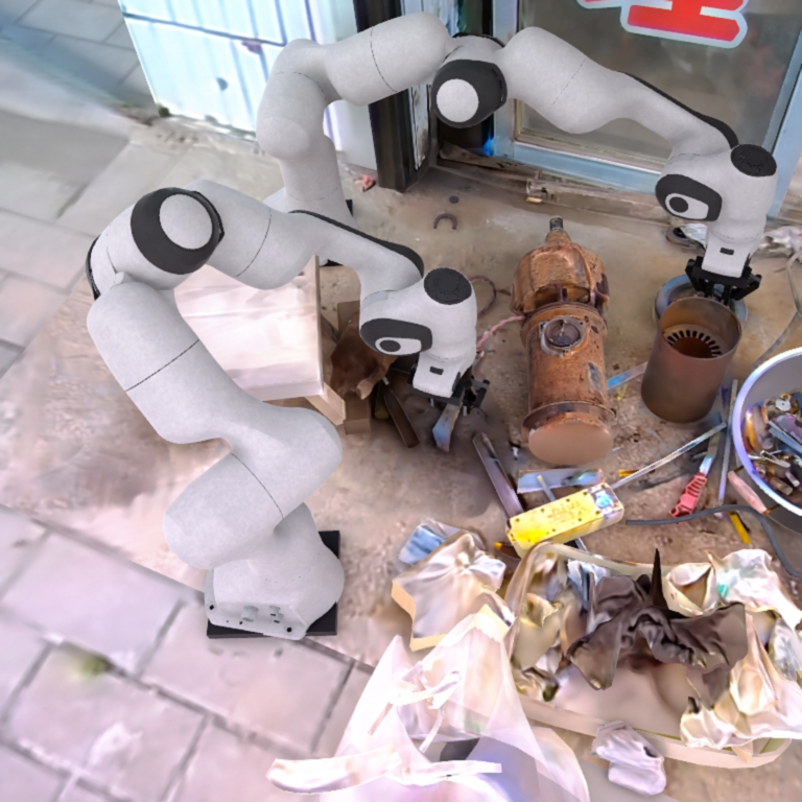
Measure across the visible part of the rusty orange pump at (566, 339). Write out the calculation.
True size ≈ 14.8 cm
Opposite edges: (522, 343), (606, 337)
Size in pixels = √((606 − 522)² + (343 − 337)²) = 84 px
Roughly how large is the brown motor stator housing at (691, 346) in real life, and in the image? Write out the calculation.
True size ≈ 22.3 cm
Opposite edges: (663, 419), (711, 299)
Size in pixels = √((711 − 663)² + (419 − 299)²) = 129 px
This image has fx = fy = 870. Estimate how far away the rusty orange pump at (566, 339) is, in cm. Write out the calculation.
Distance = focal length × true size / size in pixels = 870 × 14.8 / 84 = 153.3 cm
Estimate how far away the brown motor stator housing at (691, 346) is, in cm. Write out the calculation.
Distance = focal length × true size / size in pixels = 870 × 22.3 / 129 = 150.4 cm
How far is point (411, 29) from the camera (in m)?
1.368
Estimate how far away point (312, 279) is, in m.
1.451
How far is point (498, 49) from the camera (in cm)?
139.2
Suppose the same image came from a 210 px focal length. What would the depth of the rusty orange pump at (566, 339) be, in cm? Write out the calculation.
Distance = focal length × true size / size in pixels = 210 × 14.8 / 84 = 37.0 cm
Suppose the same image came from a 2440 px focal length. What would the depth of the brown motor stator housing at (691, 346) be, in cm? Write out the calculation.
Distance = focal length × true size / size in pixels = 2440 × 22.3 / 129 = 421.8 cm
